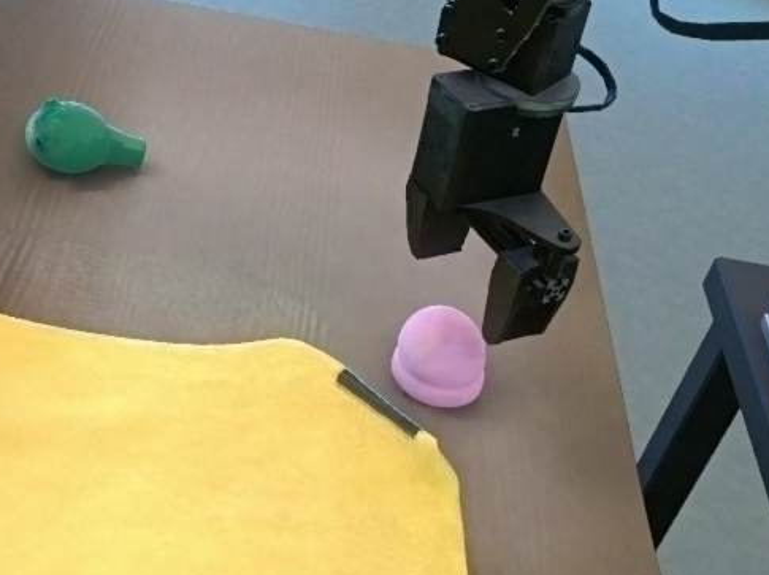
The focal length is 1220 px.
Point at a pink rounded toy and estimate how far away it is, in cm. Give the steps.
Pixel: (428, 371)
Edges: (438, 306), (438, 407)
Size in the image = 407 - 306 = 101 px
Real size ≈ 4.6 cm
Depth = focal length × real size / size in the image = 1220 × 4.6 / 101 = 55.6 cm
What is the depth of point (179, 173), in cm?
66.8
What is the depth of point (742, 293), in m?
0.66
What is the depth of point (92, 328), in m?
0.56
